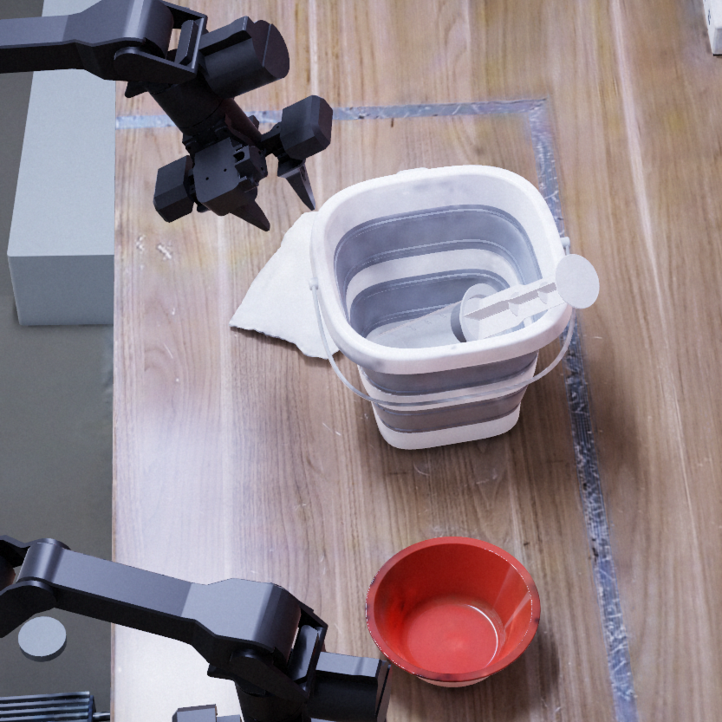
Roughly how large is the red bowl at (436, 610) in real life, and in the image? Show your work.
Physical size ~ 16.2 cm
Opposite edges: (378, 648), (526, 570)
Size in pixels = sqrt((526 - 378)**2 + (648 - 570)**2) = 167 px
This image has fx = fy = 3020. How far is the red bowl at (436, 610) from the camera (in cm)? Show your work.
Depth = focal length * physical size / size in pixels = 3020 * 16.2 / 167 = 293.0 cm
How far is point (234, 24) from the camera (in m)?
2.73
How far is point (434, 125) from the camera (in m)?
3.30
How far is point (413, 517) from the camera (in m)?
2.96
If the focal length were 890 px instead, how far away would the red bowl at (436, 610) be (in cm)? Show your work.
Depth = focal length * physical size / size in pixels = 890 * 16.2 / 167 = 86.3 cm
